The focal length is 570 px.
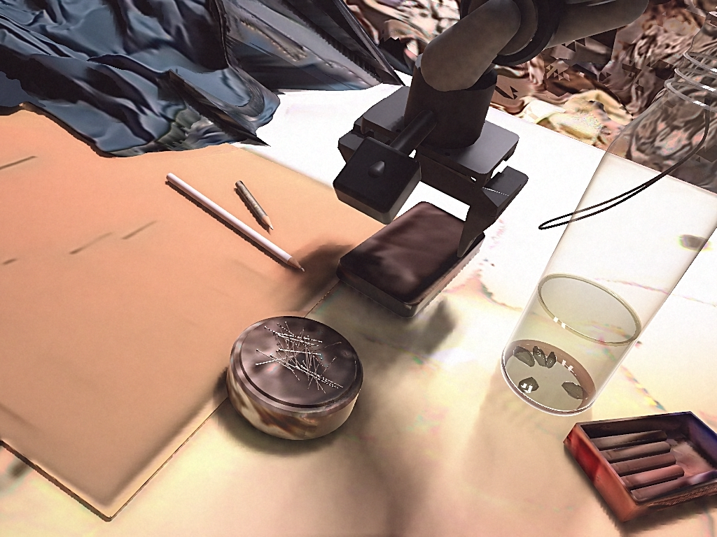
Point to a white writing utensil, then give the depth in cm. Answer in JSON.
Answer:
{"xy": [280, 252], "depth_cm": 47.4}

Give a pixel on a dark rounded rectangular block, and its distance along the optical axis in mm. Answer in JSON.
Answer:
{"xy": [390, 254], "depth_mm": 496}

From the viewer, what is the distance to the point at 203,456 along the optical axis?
0.320 meters

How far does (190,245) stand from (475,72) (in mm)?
259

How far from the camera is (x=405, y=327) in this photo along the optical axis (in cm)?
44.9

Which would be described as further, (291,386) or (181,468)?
(291,386)

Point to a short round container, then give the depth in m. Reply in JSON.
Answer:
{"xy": [297, 388], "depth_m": 0.338}

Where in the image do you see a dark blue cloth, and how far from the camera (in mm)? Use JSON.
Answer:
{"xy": [16, 94], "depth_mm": 582}

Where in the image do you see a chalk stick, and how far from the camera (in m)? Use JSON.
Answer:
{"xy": [638, 478], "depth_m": 0.364}

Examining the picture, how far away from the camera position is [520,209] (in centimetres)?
66.5

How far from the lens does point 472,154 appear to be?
0.399 metres

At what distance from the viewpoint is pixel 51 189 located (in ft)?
1.595

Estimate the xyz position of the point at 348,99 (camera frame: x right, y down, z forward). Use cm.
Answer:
(-1.5, -24.4, 82.9)

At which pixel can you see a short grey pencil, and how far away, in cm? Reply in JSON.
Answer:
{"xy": [260, 212], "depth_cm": 51.6}

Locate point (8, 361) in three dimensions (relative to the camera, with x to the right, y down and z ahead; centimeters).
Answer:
(-20.6, 5.5, 33.8)

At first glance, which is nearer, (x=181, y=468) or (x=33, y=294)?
(x=181, y=468)

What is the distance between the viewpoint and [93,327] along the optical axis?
374mm

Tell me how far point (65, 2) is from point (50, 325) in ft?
1.677

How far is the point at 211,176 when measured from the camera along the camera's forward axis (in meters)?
0.563

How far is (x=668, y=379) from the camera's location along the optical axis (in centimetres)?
47.1

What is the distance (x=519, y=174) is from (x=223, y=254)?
24.3 cm

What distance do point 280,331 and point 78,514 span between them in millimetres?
148
